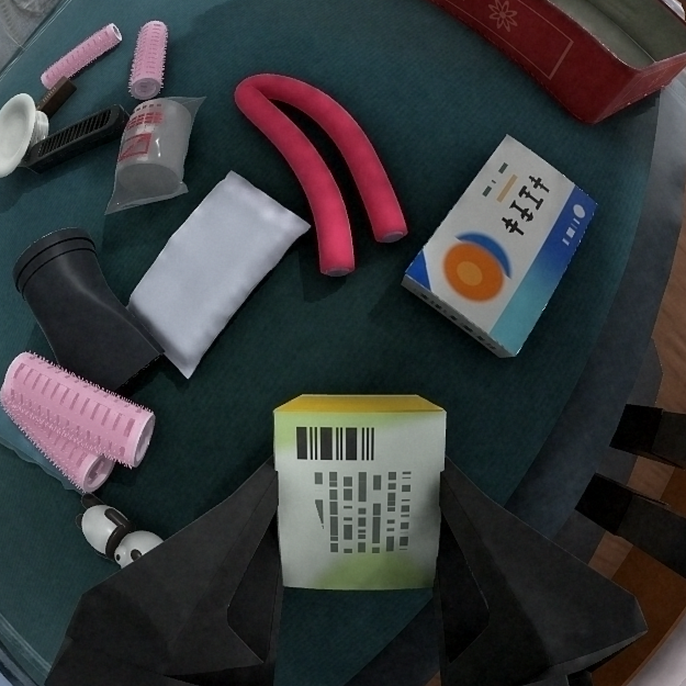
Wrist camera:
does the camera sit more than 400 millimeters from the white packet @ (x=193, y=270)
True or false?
false
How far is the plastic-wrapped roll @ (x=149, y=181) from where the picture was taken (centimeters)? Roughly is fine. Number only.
14
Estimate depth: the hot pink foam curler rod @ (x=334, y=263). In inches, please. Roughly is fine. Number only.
6
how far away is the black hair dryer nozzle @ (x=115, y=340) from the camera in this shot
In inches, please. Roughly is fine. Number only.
6
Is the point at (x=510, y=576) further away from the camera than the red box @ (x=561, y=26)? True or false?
false
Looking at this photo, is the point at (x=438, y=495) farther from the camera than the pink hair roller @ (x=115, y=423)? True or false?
false
